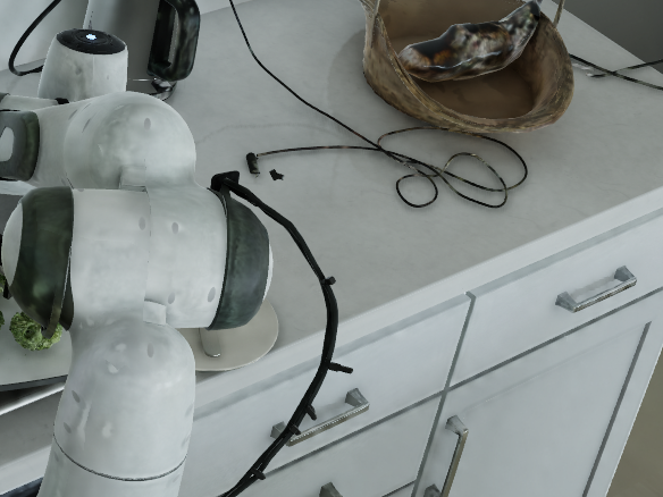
- Length of the straight line joining the brown basket located at (x=504, y=93) and the black power cable located at (x=250, y=156)? (Unit: cm) Roughly is fine.
- roughly 46 cm
- Answer this for the image: the spot at pixel (x=441, y=247) closer to the camera than the spot at pixel (x=25, y=437)?
- no
- Checking: how far is the black power cable located at (x=250, y=156) from my camera right now? (Unit: cm) Roughly is fine.
- roughly 288 cm
- Find the depth of the brown basket located at (x=504, y=93). (Unit: cm) Roughly is fine.
- roughly 315 cm
- Give me the range from the camera to the spot at pixel (x=48, y=427). (Unit: cm) Roughly is fine.
- roughly 239 cm
- Distance from the spot at pixel (x=441, y=247) to the spot at pixel (x=352, y=285)? (Unit: cm) Roughly is fine.
- roughly 16 cm
- Range to the spot at pixel (x=235, y=85)? (Unit: cm) Roughly is fine.
- roughly 303 cm
